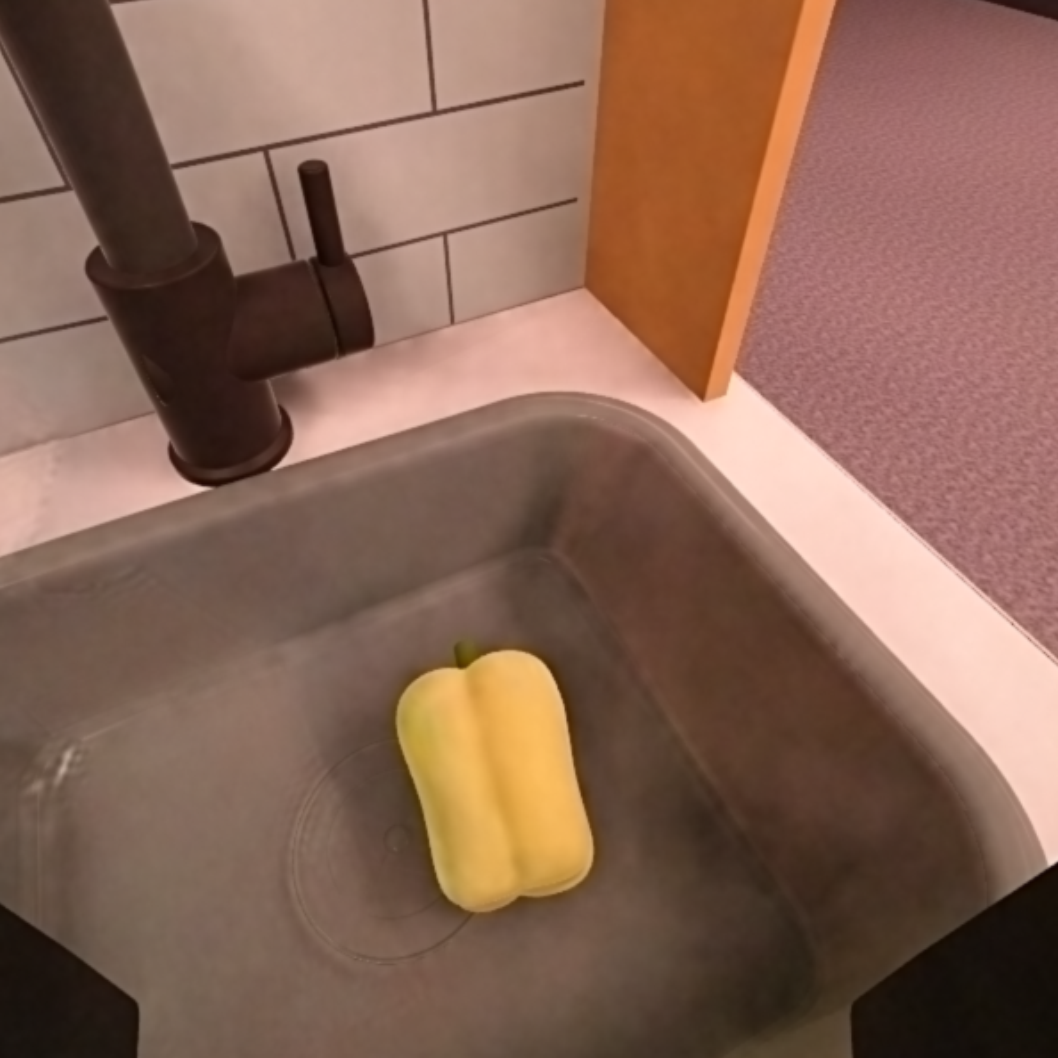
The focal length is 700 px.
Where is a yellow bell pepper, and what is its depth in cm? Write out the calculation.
Pixel: (481, 788)
Endpoints: (459, 641), (527, 895)
Apparent size = √((527 − 459)² + (895 − 641)²) = 263 px
Physical size ≈ 6.8 cm
Distance = focal length × physical size / apparent size = 700 × 6.8 / 263 = 18.1 cm
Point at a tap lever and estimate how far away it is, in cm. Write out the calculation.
Pixel: (353, 310)
Endpoints: (303, 162), (358, 352)
Apparent size = √((358 − 303)² + (352 − 162)²) = 198 px
Physical size ≈ 5.0 cm
Distance = focal length × physical size / apparent size = 700 × 5.0 / 198 = 17.7 cm
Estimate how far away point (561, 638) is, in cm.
24.0
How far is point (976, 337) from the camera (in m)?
1.271
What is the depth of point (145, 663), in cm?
21.5
